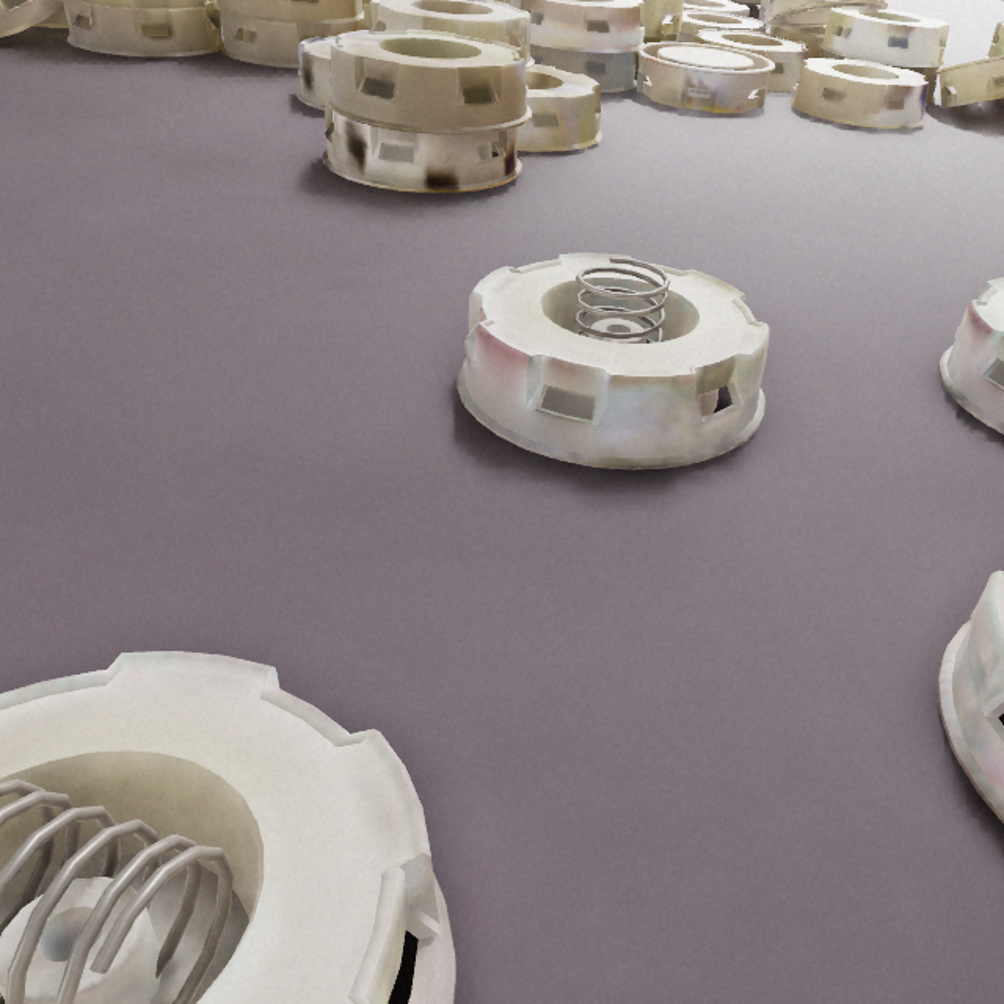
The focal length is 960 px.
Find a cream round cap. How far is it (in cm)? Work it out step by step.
Position in the image: (894, 105)
Opposite edges: (797, 82), (927, 104)
Size in the image = √((927 − 797)² + (104 − 82)²) = 132 px
True size ≈ 6.2 cm
Distance from the camera = focal length × true size ÷ size in the image = 960 × 6.2 ÷ 132 = 45.1 cm
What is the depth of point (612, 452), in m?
0.18
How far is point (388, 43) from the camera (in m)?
0.31
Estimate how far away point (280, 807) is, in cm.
9.1
